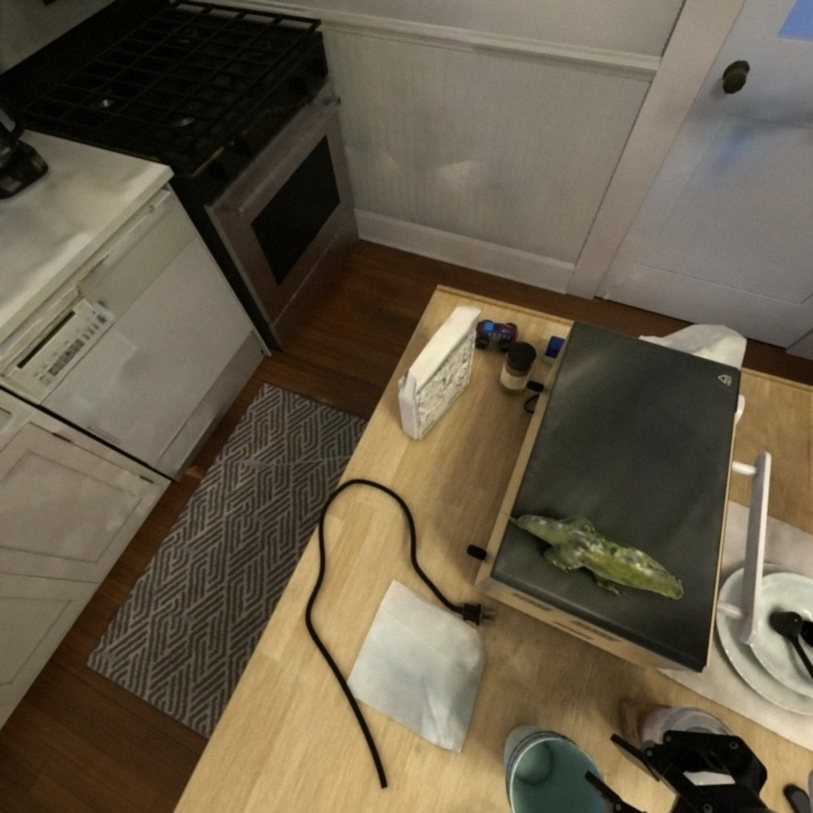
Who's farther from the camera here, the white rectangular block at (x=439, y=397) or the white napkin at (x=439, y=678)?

white rectangular block

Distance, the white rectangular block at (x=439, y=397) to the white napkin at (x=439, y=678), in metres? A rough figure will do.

0.40

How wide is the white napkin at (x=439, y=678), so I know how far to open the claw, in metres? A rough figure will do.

0.16

